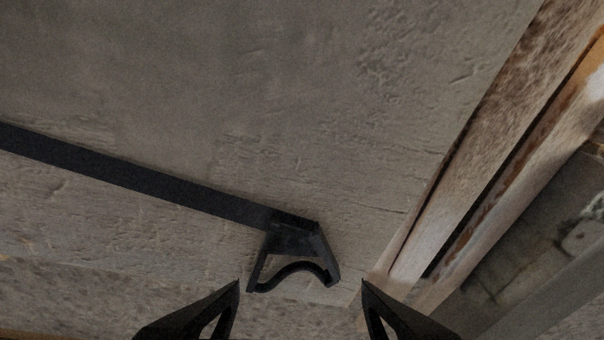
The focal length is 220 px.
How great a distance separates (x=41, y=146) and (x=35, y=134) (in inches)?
0.40

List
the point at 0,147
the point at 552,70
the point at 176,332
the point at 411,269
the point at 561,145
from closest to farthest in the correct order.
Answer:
the point at 176,332 < the point at 0,147 < the point at 552,70 < the point at 561,145 < the point at 411,269

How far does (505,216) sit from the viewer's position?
1.014m

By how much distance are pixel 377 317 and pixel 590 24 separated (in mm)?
1060

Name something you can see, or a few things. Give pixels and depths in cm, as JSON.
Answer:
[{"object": "long black bar", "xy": [43, 147], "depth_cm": 17.2}]

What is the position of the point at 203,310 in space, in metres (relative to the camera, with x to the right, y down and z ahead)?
(-0.049, 0.070, 0.108)

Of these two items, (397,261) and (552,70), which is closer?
(552,70)

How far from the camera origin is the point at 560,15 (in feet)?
2.035

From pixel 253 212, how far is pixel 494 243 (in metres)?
1.404

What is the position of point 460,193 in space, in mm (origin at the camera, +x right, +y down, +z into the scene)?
(664, 97, 912)

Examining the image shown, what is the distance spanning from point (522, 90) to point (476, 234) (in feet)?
2.261

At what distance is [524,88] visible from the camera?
0.713 m

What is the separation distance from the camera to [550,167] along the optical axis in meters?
0.887

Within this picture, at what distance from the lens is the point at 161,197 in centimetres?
19.2

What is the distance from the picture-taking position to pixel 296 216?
7.81 inches

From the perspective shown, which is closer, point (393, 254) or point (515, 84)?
point (515, 84)

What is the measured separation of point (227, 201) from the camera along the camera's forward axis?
7.58 inches

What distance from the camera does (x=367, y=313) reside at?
0.142m
